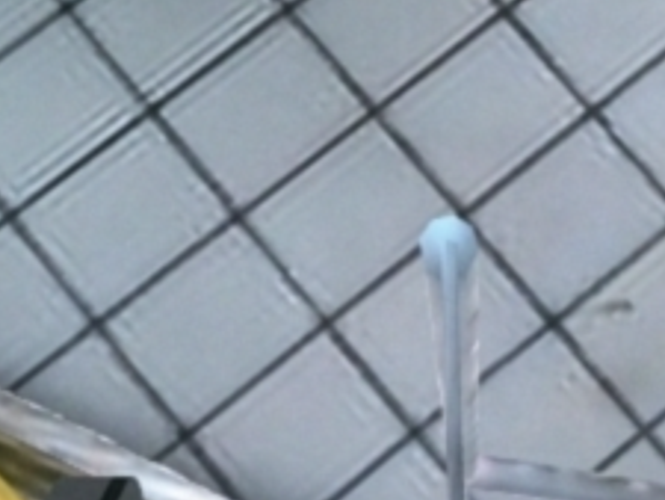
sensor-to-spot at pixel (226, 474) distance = 0.384 metres
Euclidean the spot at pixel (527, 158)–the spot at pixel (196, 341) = 0.103 metres
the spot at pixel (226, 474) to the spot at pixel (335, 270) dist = 0.062 metres
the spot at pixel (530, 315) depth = 0.392 metres
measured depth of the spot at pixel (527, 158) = 0.404 metres
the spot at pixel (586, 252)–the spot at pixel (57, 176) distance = 0.145 metres
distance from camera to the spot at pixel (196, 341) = 0.394 metres
